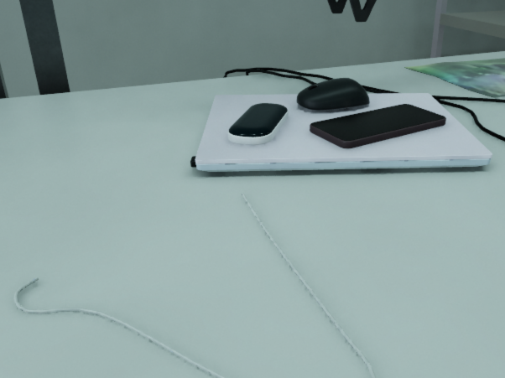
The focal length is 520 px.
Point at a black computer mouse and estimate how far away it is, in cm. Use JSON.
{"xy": [330, 91], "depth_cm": 66.8}
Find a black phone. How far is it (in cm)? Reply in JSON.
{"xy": [354, 125], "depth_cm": 60.0}
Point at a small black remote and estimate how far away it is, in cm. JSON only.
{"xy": [269, 121], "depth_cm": 59.0}
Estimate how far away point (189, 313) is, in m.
0.342
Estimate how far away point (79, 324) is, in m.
0.330
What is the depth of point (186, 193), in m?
0.502
